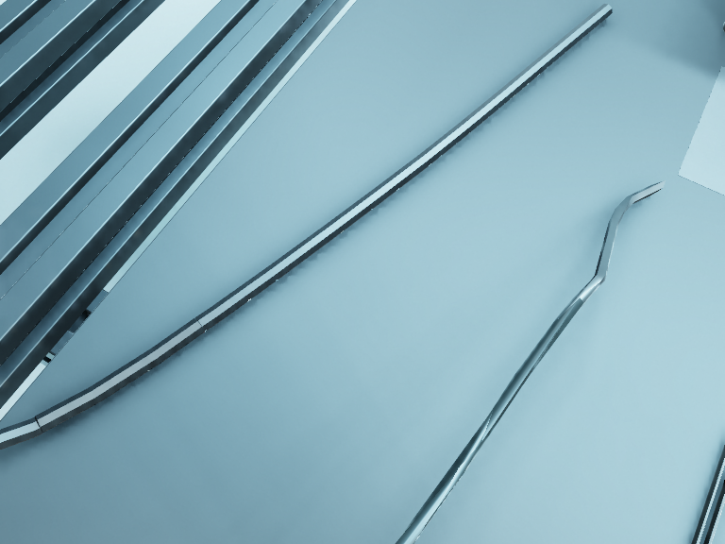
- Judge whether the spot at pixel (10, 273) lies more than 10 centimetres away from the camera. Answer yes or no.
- yes
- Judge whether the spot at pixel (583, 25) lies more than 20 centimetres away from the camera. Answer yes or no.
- yes
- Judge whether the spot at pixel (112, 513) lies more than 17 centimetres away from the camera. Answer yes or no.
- yes
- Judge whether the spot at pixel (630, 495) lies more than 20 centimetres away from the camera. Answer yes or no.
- yes
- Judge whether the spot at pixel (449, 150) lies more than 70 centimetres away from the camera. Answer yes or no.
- no
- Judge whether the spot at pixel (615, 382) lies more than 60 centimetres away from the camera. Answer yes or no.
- no
